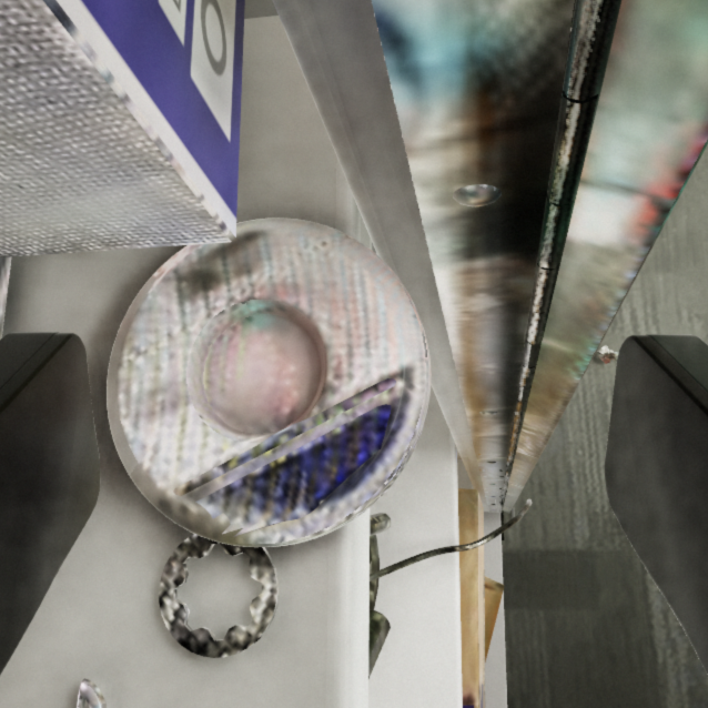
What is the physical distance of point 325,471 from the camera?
0.10 m

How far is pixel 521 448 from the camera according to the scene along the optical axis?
1.316ft

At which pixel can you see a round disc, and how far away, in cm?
(251, 451), 9.9 cm

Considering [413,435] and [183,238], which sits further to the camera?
[413,435]

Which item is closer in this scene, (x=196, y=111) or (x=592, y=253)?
(x=196, y=111)

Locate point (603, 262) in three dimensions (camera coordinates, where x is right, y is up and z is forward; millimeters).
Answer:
(40, 15, 126)

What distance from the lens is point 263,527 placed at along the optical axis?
0.321ft

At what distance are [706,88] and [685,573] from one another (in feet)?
0.15

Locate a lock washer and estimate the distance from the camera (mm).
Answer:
(267, 603), 105 mm

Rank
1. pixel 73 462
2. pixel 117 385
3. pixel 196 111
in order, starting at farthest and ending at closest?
pixel 117 385
pixel 73 462
pixel 196 111

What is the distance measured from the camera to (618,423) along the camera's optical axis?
0.09 metres

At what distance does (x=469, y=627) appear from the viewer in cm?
50.7

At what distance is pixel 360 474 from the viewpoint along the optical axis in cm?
9.7

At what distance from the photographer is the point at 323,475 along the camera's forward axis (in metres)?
0.10

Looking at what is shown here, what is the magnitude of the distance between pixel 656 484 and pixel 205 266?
0.06 m

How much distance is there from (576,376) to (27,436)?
0.16 meters

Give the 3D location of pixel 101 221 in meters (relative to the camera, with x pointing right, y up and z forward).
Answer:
(-0.022, 0.012, 0.068)

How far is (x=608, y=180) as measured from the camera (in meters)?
0.10

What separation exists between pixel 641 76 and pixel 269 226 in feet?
0.17
